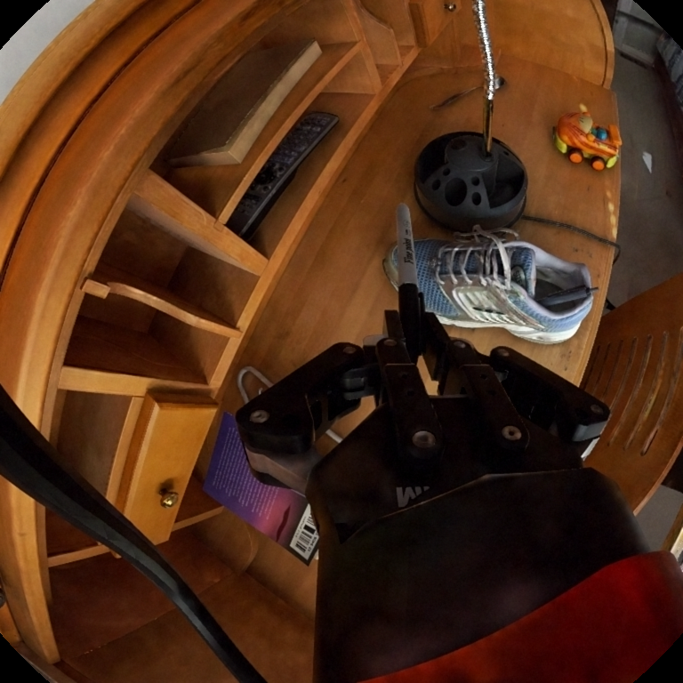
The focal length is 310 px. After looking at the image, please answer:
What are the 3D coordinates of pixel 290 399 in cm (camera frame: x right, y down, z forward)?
(-1.6, 1.8, 9.2)

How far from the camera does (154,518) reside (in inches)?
9.77

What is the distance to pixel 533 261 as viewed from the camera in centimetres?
25.6

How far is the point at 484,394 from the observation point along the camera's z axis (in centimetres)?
8.8

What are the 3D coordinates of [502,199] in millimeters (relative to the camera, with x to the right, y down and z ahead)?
(227, -199, 363)

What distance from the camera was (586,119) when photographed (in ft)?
0.942

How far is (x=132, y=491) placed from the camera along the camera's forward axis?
214 millimetres

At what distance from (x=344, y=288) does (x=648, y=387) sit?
50.3 centimetres

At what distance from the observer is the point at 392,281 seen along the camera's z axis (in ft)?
1.231

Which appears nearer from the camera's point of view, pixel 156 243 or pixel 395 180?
pixel 156 243

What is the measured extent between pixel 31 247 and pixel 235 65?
0.338m

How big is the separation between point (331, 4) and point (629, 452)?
0.646 metres

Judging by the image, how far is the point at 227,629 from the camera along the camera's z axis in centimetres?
27.1

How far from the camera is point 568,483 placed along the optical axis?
3.6 centimetres

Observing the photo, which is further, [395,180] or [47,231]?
[395,180]

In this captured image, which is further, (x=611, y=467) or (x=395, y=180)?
(x=395, y=180)

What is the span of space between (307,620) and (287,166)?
2.073ft
